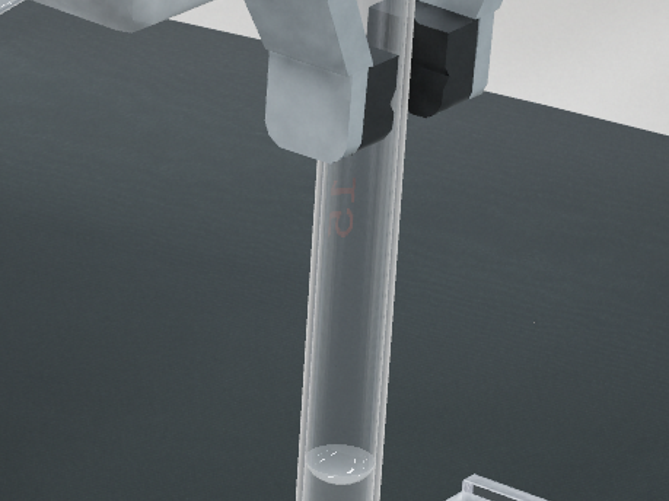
Q: How far is the surface at (459, 114) away from the surface at (659, 328)?
A: 0.16 m
Q: How far is the surface at (115, 348) away from the surface at (516, 102)?
A: 0.22 m
Q: How far is the surface at (153, 485) away from the surface at (274, 191)?
A: 0.20 m
Q: Which would the camera see as farther away: the surface at (274, 191) or the surface at (153, 485)?
A: the surface at (274, 191)
Q: What distance separates the surface at (38, 233) from the camera?
A: 1.28 m
Q: Estimate the distance between the camera and the surface at (115, 348).
A: 1.21 m
